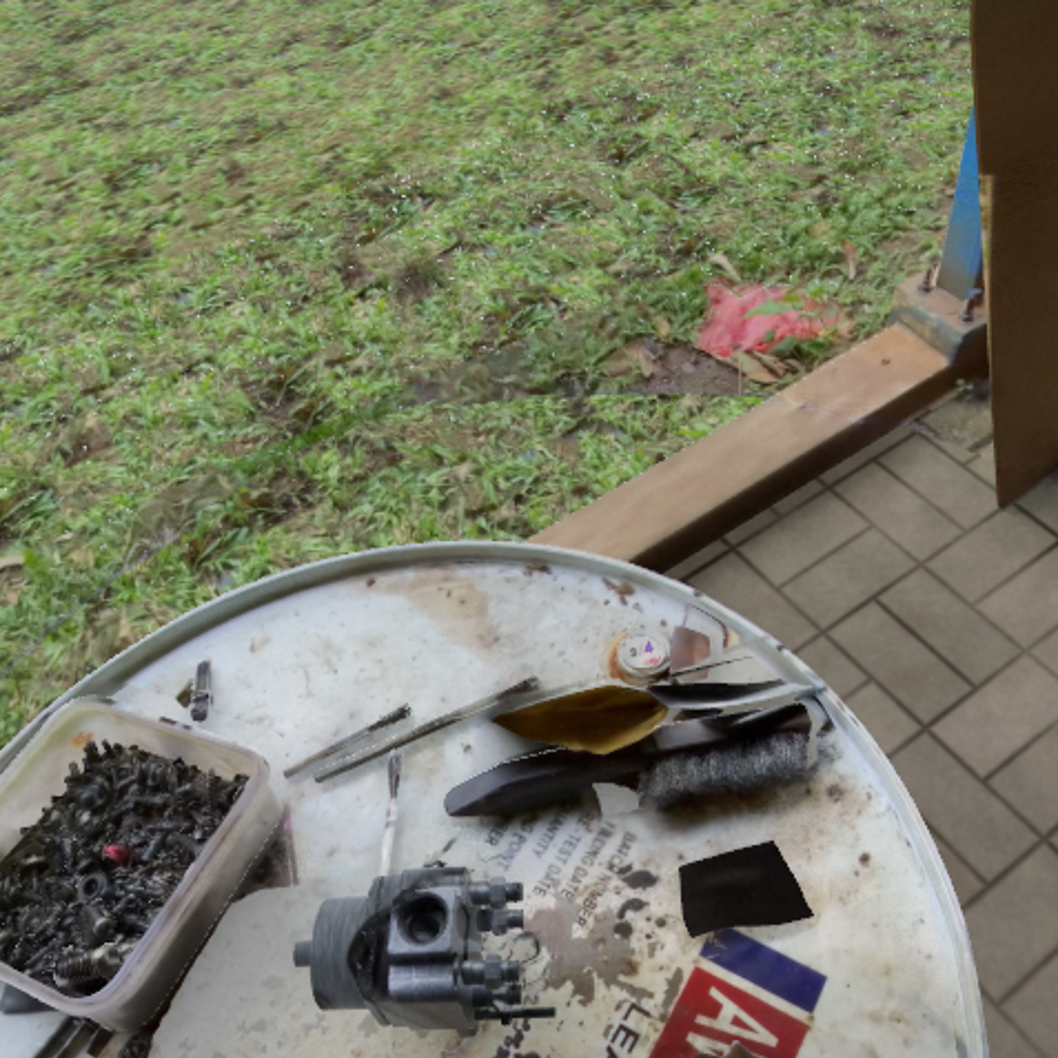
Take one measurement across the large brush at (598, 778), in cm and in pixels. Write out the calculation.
Physical span ≈ 21.2 cm
Opposite edges: (443, 809), (809, 736)
Span in pixels = √((809 - 443)² + (809 - 736)²) = 373 px
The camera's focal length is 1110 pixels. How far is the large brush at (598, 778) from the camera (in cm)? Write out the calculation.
Distance = focal length · physical span / span in pixels = 1110 · 21.2 / 373 = 63.1 cm
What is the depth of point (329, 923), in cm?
52.2
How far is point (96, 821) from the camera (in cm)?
62.7
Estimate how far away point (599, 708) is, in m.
0.655
